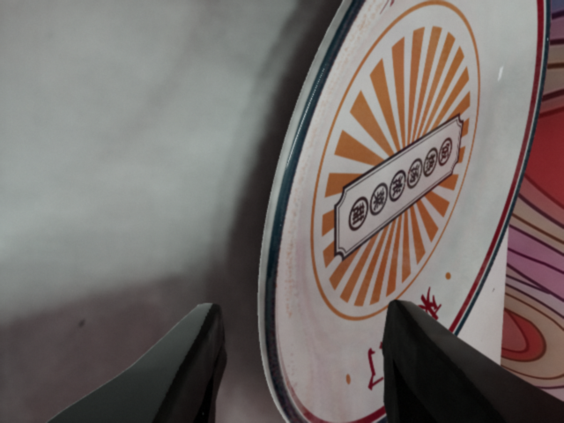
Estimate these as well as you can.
Q1. Please check if the fingers are aligned to the surface at x=493, y=20 within 1.8 inches.
A1. No.

Q2. I'm teleoperating. How do I nudge the gripper in its own frame to get to the surface at x=175, y=38? Report lengths in inches.
A2. Left by 1.1 inches; up by 2.2 inches; forward by 1.1 inches.

Q3. With a tolerance of 0.7 inches, is the gripper pointed at the surface at x=372, y=233?
A3. No.

Q4. How far must the end effector move forward until its tips are level with the surface at x=493, y=20? Report lengths in inches.
A4. Around 5.4 inches.

Q5. How far forward of the tool tip is the surface at x=372, y=233, along the tool axis? Report lengths in inches.
A5. Around 3.3 inches.

